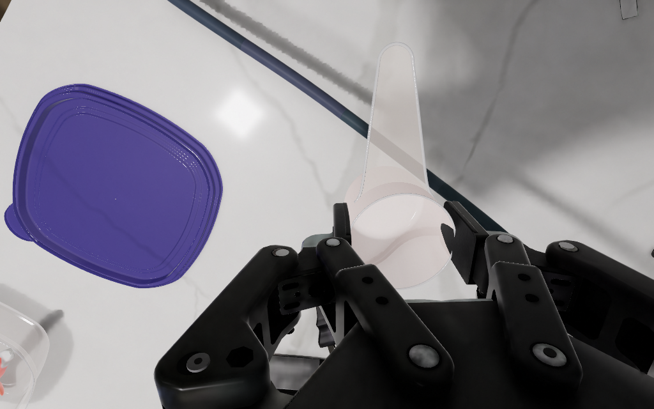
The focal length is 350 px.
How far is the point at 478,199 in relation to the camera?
12.59 inches

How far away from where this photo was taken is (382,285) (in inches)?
3.62

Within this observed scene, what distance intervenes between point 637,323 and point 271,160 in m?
0.259

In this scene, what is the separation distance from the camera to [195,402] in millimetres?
72

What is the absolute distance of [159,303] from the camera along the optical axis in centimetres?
36.8

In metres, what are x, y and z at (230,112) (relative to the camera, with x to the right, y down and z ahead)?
(-0.081, -0.076, 0.292)

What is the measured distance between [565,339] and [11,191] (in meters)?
0.421

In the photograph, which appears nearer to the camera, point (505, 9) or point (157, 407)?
point (505, 9)

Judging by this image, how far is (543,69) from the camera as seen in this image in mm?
278

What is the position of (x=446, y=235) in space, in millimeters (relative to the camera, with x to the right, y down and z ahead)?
(55, 14, 162)

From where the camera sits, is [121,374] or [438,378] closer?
[438,378]

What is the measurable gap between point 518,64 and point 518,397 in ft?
0.915

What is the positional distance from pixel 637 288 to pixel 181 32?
30.5cm

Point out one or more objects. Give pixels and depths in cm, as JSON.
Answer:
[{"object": "measuring scoop", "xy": [382, 191], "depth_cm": 15.0}, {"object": "dark blue cable", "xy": [283, 69], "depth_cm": 23.5}, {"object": "purple lid", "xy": [83, 179], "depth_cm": 31.1}]

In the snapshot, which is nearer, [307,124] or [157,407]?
[307,124]

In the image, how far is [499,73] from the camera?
27.9 centimetres

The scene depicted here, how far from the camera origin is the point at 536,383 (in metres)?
0.068

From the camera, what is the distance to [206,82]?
283 millimetres
